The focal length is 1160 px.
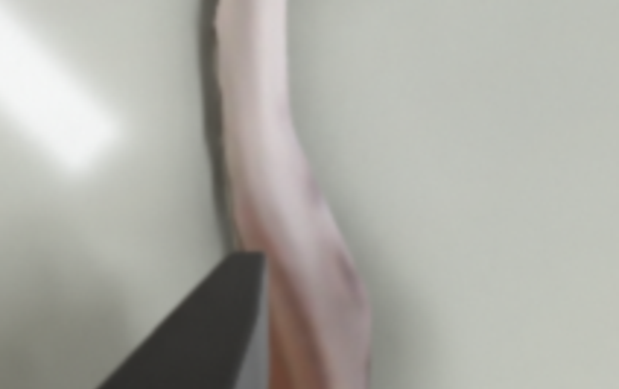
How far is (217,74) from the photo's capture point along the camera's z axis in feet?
0.390

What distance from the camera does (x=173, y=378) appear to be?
0.200 feet

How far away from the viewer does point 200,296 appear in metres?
0.076

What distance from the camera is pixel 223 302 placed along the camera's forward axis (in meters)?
0.075

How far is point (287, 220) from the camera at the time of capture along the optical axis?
122 mm

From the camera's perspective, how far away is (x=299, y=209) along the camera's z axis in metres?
0.122

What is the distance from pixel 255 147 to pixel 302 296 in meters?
0.017

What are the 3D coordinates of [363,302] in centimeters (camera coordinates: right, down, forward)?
(0.6, 1.2, 12.5)

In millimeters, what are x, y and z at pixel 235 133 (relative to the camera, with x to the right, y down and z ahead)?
(-8, -6, 120)

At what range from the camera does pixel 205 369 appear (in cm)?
6.2

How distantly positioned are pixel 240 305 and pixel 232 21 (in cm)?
5.0

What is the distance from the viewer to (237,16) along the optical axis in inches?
4.64

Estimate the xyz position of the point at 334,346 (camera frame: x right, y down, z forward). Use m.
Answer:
(0.003, 0.016, 0.125)

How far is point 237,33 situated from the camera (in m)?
0.118
